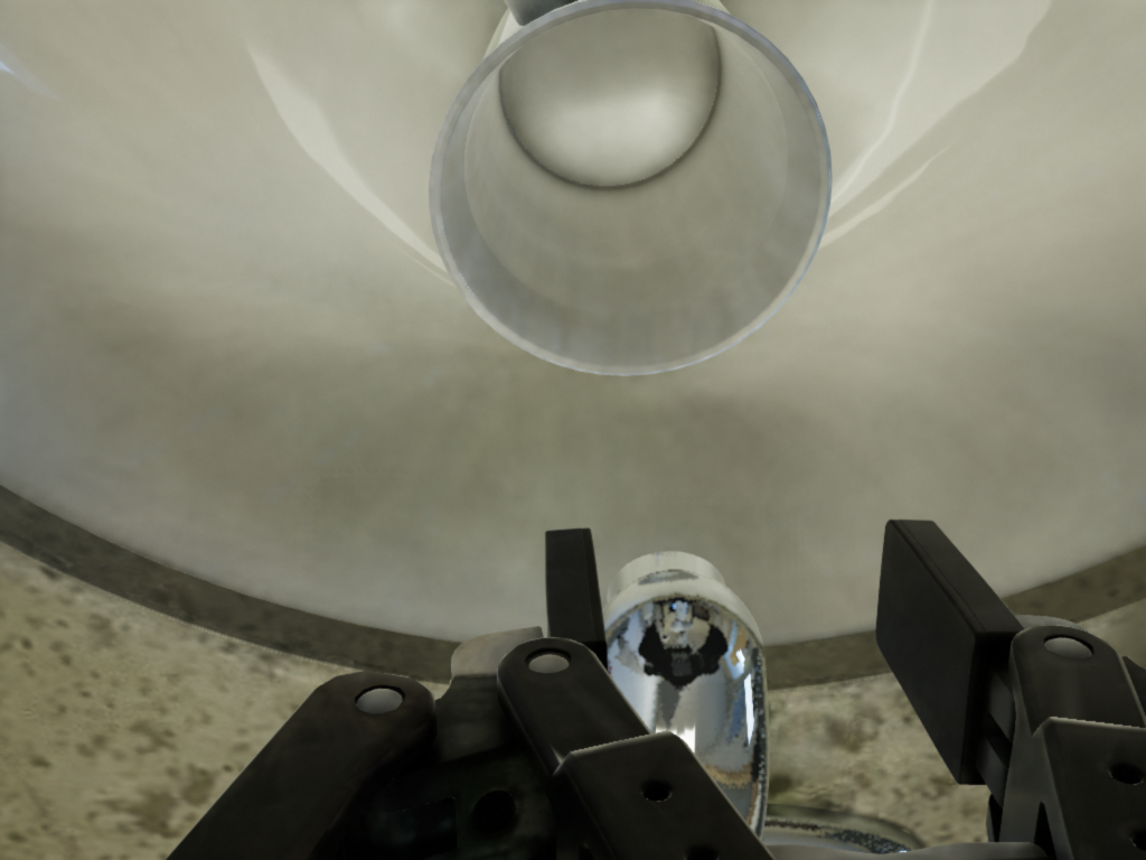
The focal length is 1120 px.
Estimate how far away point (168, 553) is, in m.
0.282
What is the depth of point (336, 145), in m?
0.361
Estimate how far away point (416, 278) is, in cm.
38.6
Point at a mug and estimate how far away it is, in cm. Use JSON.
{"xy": [665, 120], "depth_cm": 35.0}
